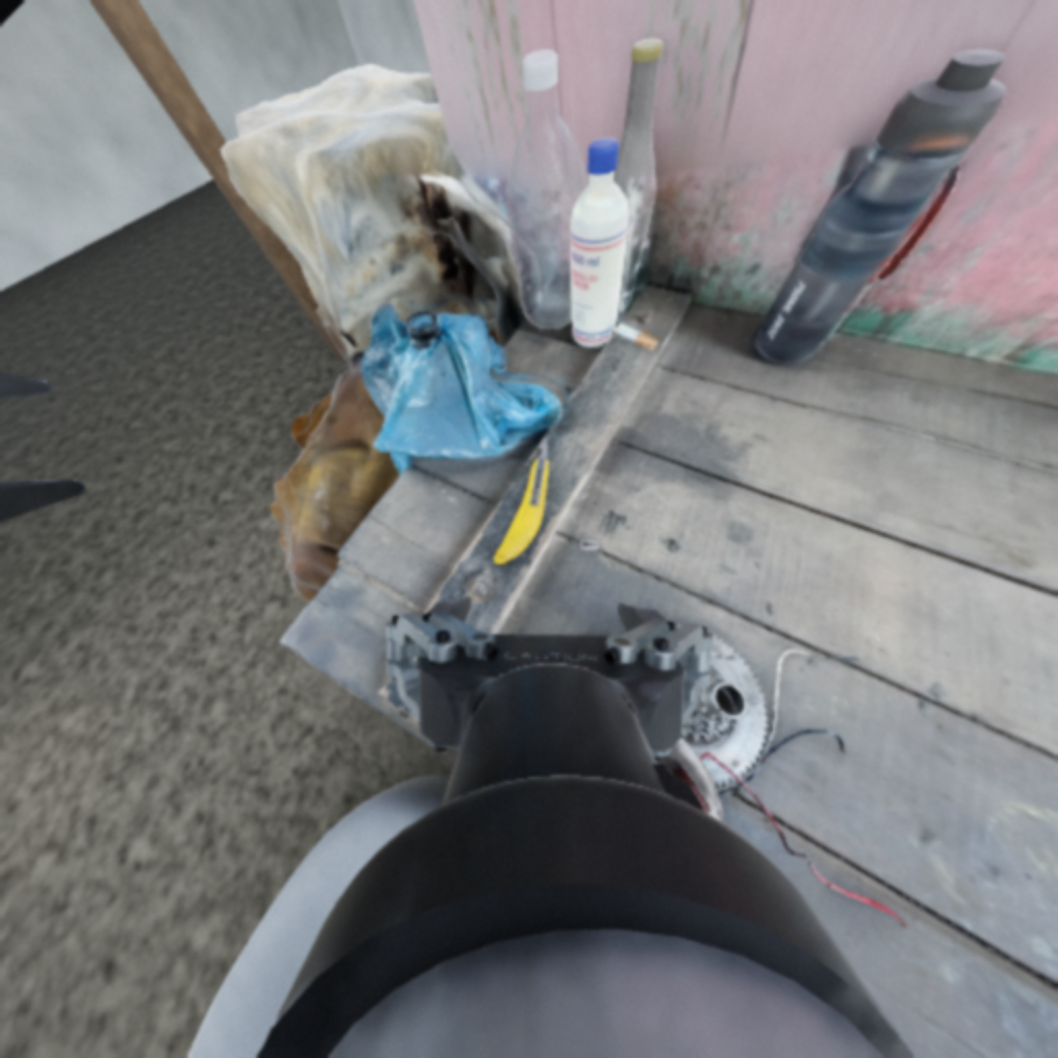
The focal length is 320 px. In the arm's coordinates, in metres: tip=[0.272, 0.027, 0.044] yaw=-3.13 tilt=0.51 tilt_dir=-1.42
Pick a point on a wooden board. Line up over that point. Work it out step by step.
Wooden board: at (610, 381)
Where the gripper would land: (548, 622)
Error right in the image: about 0.078 m
Error up in the image: about 0.303 m
Image right, in the arm's axes = (cos(yaw), sin(yaw)) = (cos(-3.13), sin(-3.13)) = (-1.000, -0.012)
Image up, in the arm's axes = (-sin(yaw), cos(yaw)) = (0.012, -1.000)
Move = error right * image right + error up * image up = 0.078 * (-1.000, -0.012) + 0.303 * (0.012, -1.000) = (-0.074, -0.304) m
New position = tip + move = (0.272, 0.027) + (-0.074, -0.304) = (0.198, -0.277) m
Length of the move = sqrt((-0.074)^2 + (-0.304)^2) = 0.313 m
Lined up before moving (within 0.02 m)? 0.313 >= 0.02, so no
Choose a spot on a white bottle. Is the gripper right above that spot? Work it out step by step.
White bottle: at (594, 251)
Where the gripper would land: (548, 622)
Error right in the image: about 0.050 m
Error up in the image: about 0.384 m
Image right, in the arm's axes = (cos(yaw), sin(yaw)) = (cos(-3.13), sin(-3.13)) = (-1.000, -0.012)
Image up, in the arm's axes = (-sin(yaw), cos(yaw)) = (0.012, -1.000)
Move = error right * image right + error up * image up = 0.050 * (-1.000, -0.012) + 0.384 * (0.012, -1.000) = (-0.045, -0.385) m
New position = tip + move = (0.272, 0.027) + (-0.045, -0.385) = (0.227, -0.358) m
Length of the move = sqrt((-0.045)^2 + (-0.385)^2) = 0.388 m
Lined up (within 0.02 m)? 0.388 >= 0.02, so no
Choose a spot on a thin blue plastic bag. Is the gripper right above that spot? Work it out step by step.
Thin blue plastic bag: at (406, 375)
Where the gripper would land: (548, 622)
Error right in the image: about -0.188 m
Error up in the image: about 0.301 m
Image right, in the arm's axes = (cos(yaw), sin(yaw)) = (cos(-3.13), sin(-3.13)) = (-1.000, -0.012)
Image up, in the arm's axes = (-sin(yaw), cos(yaw)) = (0.012, -1.000)
Move = error right * image right + error up * image up = -0.188 * (-1.000, -0.012) + 0.301 * (0.012, -1.000) = (0.192, -0.299) m
New position = tip + move = (0.272, 0.027) + (0.192, -0.299) = (0.464, -0.272) m
Length of the move = sqrt(0.192^2 + (-0.299)^2) = 0.355 m
Lined up (within 0.02 m)? 0.355 >= 0.02, so no
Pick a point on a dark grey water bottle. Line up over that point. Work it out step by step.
Dark grey water bottle: at (811, 292)
Where the gripper would land: (548, 622)
Error right in the image: about 0.281 m
Error up in the image: about 0.338 m
Image right, in the arm's axes = (cos(yaw), sin(yaw)) = (cos(-3.13), sin(-3.13)) = (-1.000, -0.012)
Image up, in the arm's axes = (-sin(yaw), cos(yaw)) = (0.012, -1.000)
Move = error right * image right + error up * image up = 0.281 * (-1.000, -0.012) + 0.338 * (0.012, -1.000) = (-0.277, -0.341) m
New position = tip + move = (0.272, 0.027) + (-0.277, -0.341) = (-0.005, -0.314) m
Length of the move = sqrt((-0.277)^2 + (-0.341)^2) = 0.439 m
Lined up before moving (within 0.02 m)? 0.439 >= 0.02, so no
